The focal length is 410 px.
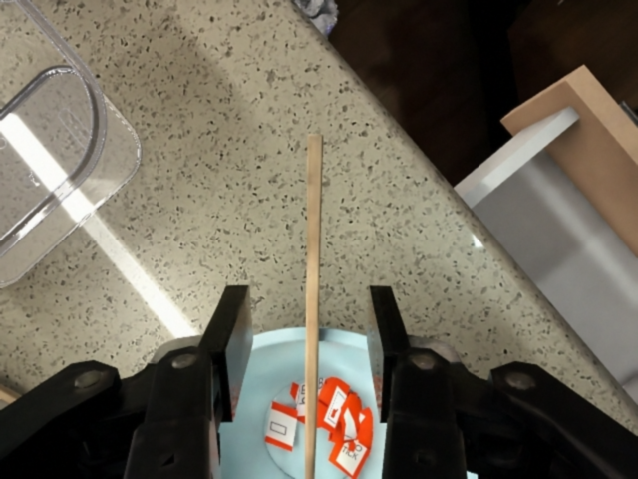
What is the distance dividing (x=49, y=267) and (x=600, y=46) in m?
1.356

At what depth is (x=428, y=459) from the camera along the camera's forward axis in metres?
0.063

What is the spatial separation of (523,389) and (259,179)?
235 mm

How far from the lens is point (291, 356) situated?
10.45 inches

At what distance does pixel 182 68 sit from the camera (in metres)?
0.289

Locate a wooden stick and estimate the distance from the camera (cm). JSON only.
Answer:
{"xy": [313, 314], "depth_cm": 19.6}

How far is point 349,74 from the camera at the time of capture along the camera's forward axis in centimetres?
28.9

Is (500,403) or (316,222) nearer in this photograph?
(500,403)

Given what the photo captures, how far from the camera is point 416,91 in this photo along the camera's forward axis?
1.128 m

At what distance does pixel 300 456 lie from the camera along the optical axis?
292 millimetres

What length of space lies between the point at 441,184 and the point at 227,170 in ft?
0.490

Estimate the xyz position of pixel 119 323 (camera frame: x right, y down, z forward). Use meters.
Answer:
(-0.143, 0.060, 0.297)

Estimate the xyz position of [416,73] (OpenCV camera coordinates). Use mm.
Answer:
(265, -452, 1127)

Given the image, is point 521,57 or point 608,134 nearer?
point 608,134

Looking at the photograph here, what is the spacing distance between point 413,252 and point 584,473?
222 millimetres

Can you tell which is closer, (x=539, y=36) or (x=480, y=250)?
(x=480, y=250)

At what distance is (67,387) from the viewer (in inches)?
3.24

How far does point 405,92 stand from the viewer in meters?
1.129
